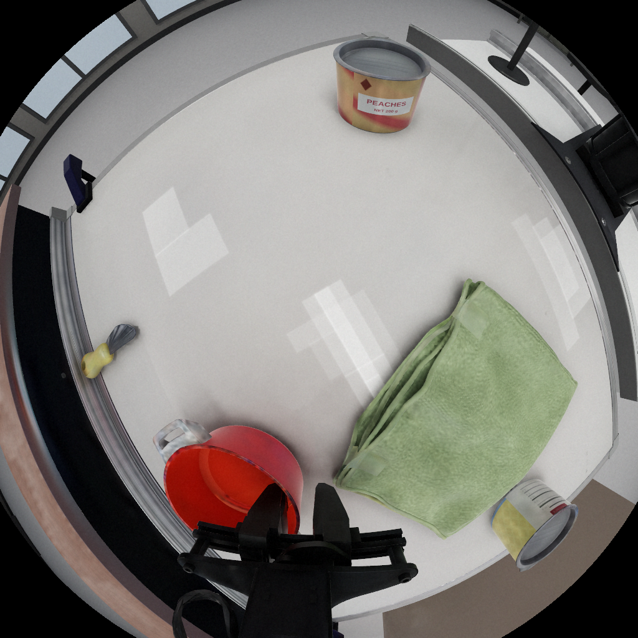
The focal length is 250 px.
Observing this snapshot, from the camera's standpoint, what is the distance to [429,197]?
15.3 cm

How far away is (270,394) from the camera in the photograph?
0.517ft

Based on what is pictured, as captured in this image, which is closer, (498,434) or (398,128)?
(498,434)

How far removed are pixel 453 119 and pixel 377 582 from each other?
0.316 m

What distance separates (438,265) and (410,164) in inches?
3.15

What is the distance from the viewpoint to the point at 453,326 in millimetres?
136

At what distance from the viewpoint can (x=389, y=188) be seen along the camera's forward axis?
156mm

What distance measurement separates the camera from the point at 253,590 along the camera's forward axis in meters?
0.049

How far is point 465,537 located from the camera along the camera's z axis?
0.458 ft

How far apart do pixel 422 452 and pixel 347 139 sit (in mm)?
227

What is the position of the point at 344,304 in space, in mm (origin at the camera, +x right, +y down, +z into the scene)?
(16, -9, 156)

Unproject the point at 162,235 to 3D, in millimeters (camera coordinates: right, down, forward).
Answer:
(-126, -67, 169)

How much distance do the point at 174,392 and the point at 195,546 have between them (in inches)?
4.55

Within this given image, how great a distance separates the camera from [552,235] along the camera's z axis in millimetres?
143

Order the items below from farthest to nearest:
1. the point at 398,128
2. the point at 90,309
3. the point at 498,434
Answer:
the point at 90,309 → the point at 398,128 → the point at 498,434

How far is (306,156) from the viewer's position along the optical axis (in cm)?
16.2
